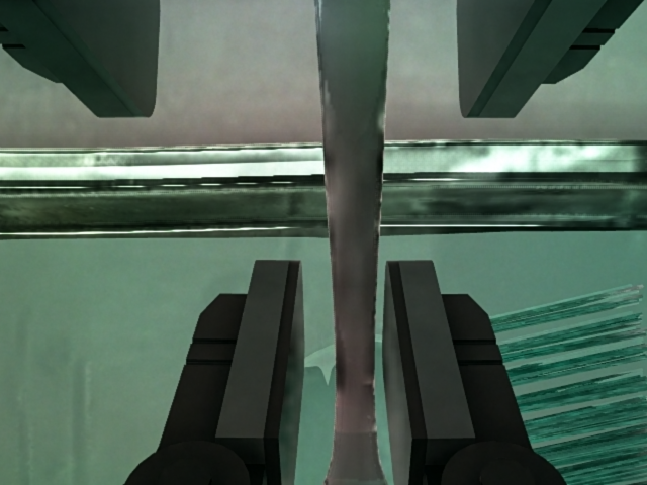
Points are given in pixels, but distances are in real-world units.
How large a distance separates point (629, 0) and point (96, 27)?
0.06 m

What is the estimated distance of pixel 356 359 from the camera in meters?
0.11

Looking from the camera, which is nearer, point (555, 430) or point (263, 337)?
point (263, 337)

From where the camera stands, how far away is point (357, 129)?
107mm

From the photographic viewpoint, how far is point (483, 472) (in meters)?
0.06

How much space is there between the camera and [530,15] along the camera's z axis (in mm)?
65

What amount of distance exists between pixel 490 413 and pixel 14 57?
2.81 inches

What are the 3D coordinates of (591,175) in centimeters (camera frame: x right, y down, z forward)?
(6.7, -1.7, 16.8)

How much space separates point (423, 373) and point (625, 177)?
114 millimetres

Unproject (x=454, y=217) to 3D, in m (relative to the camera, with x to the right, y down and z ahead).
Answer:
(0.036, -0.007, 0.186)

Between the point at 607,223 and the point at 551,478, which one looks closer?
the point at 551,478

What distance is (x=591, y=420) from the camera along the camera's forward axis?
182 millimetres

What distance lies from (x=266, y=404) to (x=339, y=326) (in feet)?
0.12

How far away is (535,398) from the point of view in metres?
0.18

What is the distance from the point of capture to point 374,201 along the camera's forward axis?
0.11 m

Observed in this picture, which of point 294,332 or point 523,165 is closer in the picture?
point 294,332

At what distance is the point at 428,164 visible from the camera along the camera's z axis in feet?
0.56

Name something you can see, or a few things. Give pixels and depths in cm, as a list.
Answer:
- silver spoon (351, 36): 10.6 cm
- green brush (642, 459): 18.2 cm
